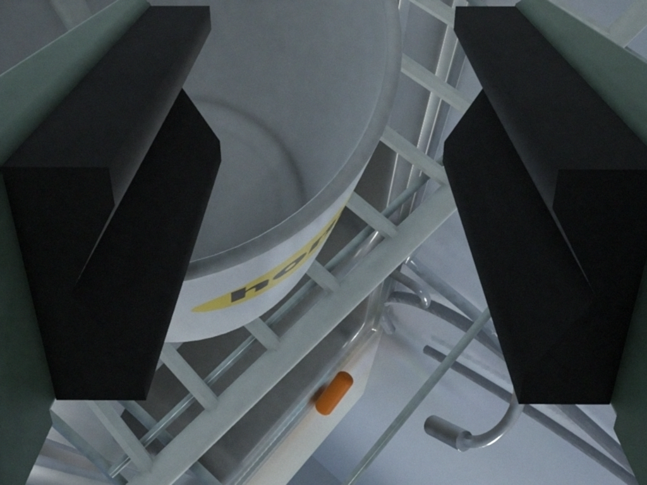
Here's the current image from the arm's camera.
Tell me if the spot at pixel (226, 162) is nearer to the camera than 10 inches.
Answer:
yes
How far apart, point to point, are the spot at pixel (370, 276) and the steel sink at (261, 454)?
Answer:
48.5 inches
What's the z-distance of the spot at pixel (152, 59) from the camera?
Answer:
2.9 inches
Give me the depth of the steel sink at (261, 454).
Answer:
55.4 inches
For this image, determine the depth of the grey metal tap at (432, 428).
Answer:
42.2 inches
